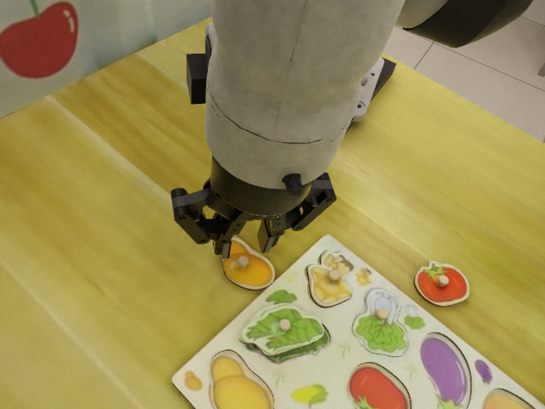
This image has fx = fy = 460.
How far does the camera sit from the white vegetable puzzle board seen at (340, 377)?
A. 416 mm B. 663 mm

A

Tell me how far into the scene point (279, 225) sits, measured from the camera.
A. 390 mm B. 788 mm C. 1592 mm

A

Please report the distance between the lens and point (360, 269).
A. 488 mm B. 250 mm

A

